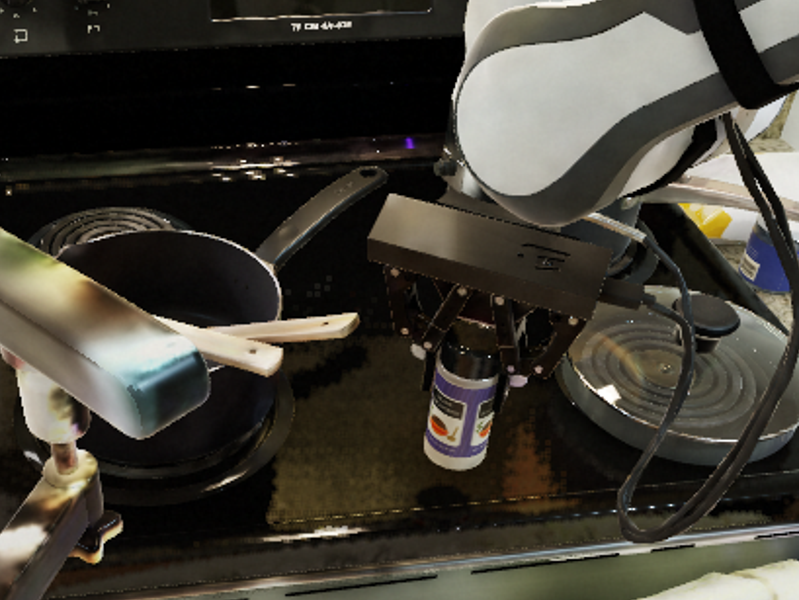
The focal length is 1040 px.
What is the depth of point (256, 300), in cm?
88.9
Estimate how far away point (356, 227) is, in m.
1.101
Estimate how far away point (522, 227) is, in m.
0.588
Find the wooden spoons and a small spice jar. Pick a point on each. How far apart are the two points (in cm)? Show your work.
Wooden spoons: pixel (348, 325), depth ≈ 71.6 cm
Small spice jar: pixel (462, 428), depth ≈ 75.6 cm
Gap in the image plane ≈ 11.3 cm
Depth gap = 75.6 − 71.6 = 4.0 cm
Straight-line distance = √(gap in the image plane² + depth gap²) = √(11.3² + 4.0²) = 12.0 cm
